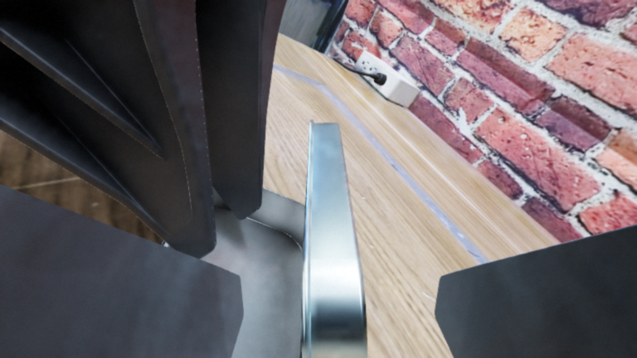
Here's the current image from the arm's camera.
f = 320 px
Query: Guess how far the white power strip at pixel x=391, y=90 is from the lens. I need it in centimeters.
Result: Estimated at 60.1 centimeters.
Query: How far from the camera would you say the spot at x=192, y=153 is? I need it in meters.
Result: Depth: 0.082 meters.
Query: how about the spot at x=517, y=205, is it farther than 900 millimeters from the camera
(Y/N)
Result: N.
